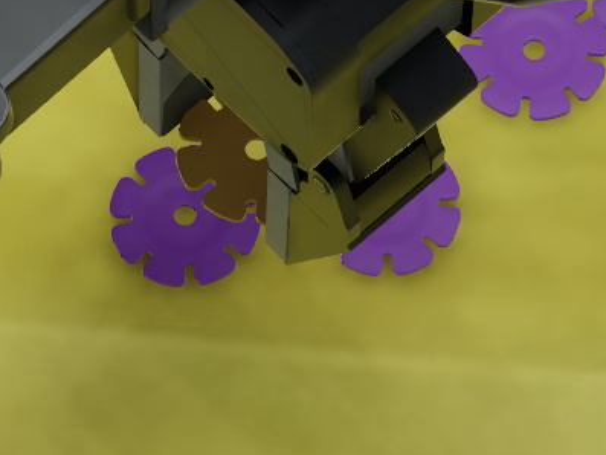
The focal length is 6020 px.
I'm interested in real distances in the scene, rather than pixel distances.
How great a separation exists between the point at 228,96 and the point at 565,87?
0.197 meters

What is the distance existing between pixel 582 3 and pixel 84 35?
29.0 centimetres

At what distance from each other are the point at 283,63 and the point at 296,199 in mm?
95

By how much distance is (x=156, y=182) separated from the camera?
1291 millimetres

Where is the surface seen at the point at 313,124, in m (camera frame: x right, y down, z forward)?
(0.002, -0.019, 1.088)

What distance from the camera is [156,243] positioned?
128.6 centimetres

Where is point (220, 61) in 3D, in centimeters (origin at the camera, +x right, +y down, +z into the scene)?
(-1.5, -3.0, 110.4)

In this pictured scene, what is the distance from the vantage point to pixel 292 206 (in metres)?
1.174

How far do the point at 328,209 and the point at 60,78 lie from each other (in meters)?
0.130

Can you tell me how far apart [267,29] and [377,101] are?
44 mm

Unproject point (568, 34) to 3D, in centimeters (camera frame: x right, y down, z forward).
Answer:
(5.7, -4.2, 130.2)

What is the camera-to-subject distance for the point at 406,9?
1082 millimetres

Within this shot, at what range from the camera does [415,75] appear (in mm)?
1105

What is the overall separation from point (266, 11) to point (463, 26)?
5.6 centimetres

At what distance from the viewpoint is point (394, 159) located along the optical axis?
116.1 cm

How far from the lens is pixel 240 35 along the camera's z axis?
1085 mm

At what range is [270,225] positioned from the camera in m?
1.191

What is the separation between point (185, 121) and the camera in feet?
3.969
